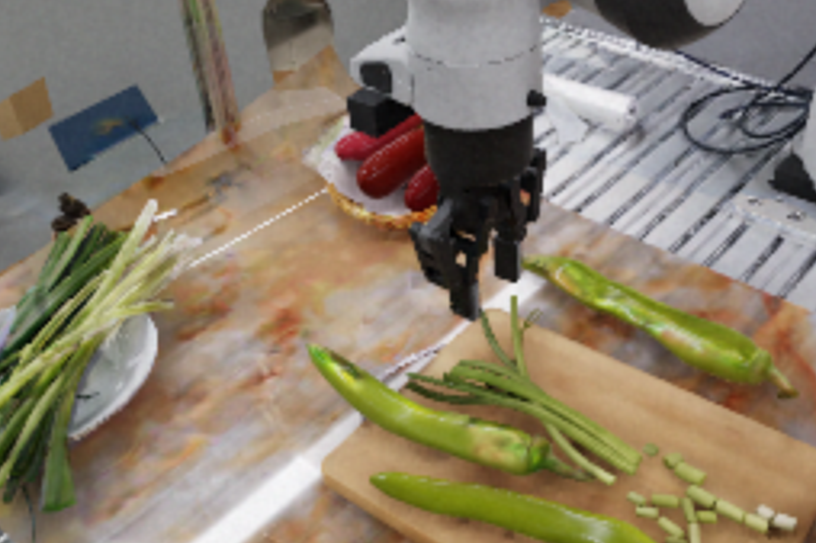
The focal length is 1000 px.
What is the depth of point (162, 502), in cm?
78.2
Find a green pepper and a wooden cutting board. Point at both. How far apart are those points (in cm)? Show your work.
Green pepper: at (502, 451), depth ≈ 75.0 cm
Wooden cutting board: at (560, 371), depth ≈ 85.6 cm
Difference across the image ≈ 6.7 cm
Depth difference = 85.6 - 75.0 = 10.6 cm
Distance = sqrt(difference across the image^2 + depth difference^2) = sqrt(6.7^2 + 10.6^2) = 12.5 cm
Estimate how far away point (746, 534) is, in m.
0.710
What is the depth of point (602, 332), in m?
0.922
